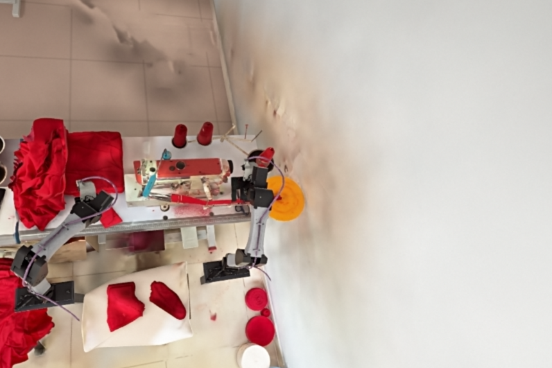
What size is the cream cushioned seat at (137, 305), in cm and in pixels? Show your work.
Physical span ≈ 54.1 cm
Opposite edges: (82, 311), (189, 301)
Span in the image = √((189 - 82)² + (311 - 301)²) = 107 px
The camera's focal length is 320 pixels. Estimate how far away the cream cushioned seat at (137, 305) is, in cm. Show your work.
Distance = focal length · physical span / span in the image = 320 · 54.1 / 107 = 161.8 cm
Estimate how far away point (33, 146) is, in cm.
132.8
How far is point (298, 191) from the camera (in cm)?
165.9
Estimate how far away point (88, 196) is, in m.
1.306
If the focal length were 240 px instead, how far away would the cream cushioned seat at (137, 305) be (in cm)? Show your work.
Distance = focal length · physical span / span in the image = 240 · 54.1 / 107 = 121.3 cm
